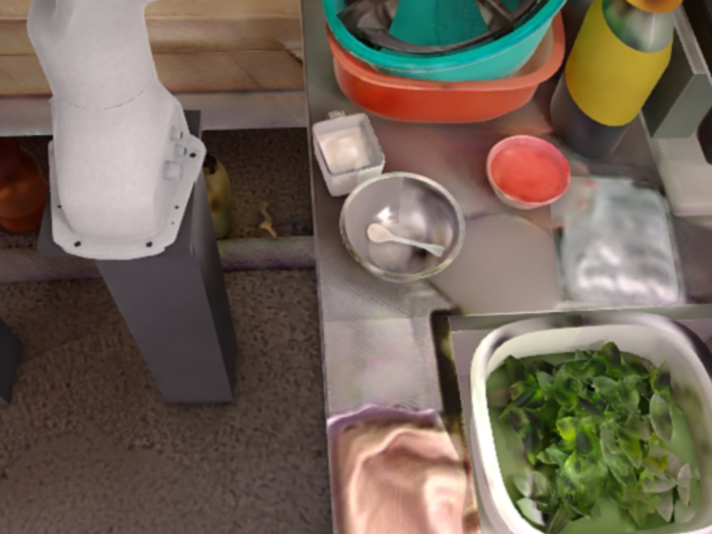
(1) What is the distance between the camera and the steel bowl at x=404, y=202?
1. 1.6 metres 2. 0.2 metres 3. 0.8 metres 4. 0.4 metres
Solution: 3
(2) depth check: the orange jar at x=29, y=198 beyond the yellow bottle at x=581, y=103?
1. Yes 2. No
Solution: 1
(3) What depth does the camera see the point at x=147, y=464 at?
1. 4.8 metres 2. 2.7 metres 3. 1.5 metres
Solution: 3
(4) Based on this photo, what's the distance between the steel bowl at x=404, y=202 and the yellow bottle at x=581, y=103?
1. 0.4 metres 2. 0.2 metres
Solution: 2
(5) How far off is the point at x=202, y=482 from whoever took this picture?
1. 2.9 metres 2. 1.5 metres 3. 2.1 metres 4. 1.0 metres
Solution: 2
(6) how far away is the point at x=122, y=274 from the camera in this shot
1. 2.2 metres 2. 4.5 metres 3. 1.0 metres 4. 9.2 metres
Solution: 3
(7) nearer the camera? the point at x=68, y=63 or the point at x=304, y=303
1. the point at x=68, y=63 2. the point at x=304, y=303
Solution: 1
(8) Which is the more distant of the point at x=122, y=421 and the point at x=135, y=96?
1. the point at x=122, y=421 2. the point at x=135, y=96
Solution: 1
